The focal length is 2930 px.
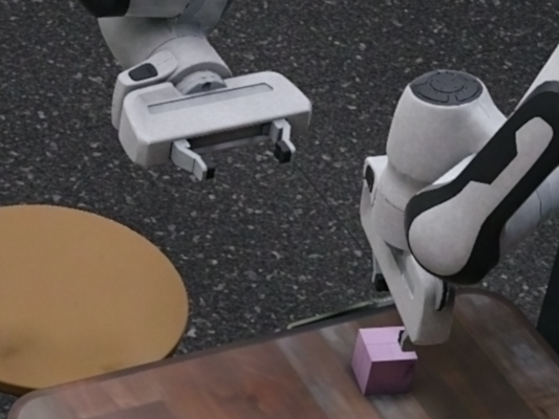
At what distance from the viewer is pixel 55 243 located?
3.500 metres

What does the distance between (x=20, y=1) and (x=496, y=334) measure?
67.81 inches

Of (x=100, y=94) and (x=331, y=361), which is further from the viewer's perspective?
(x=100, y=94)

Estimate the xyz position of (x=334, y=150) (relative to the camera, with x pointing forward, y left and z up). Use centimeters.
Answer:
(446.6, -8.3, 9.0)

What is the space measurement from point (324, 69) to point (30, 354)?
1388 mm

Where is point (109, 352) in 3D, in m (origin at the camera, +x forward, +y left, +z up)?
(3.363, 0.195, -0.164)

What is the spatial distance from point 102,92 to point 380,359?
1594 millimetres

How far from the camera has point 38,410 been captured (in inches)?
114.91

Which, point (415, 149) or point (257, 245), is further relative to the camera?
point (257, 245)

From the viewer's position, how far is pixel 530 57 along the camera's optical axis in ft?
15.545

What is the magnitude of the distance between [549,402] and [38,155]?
4.856ft

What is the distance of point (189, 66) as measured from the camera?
9.907 feet

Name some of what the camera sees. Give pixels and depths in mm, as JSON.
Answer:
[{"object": "stool", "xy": [85, 313], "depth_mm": 3409}, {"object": "purple block", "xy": [382, 365], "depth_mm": 2982}]

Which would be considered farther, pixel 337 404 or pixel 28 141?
pixel 28 141

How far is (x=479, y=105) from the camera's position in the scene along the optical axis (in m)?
2.776

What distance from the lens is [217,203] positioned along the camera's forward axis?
4322mm

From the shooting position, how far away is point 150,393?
9.719 ft

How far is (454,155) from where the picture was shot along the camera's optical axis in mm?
2793
